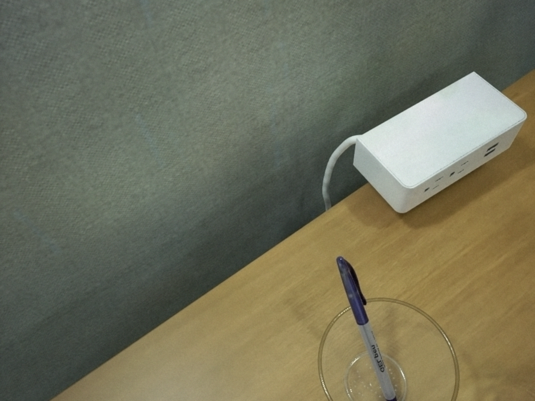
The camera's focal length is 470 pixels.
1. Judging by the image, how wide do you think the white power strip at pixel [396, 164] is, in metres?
about 0.079 meters
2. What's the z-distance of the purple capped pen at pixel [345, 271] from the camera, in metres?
about 0.328 meters
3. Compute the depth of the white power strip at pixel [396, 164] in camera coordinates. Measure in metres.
about 0.404 meters
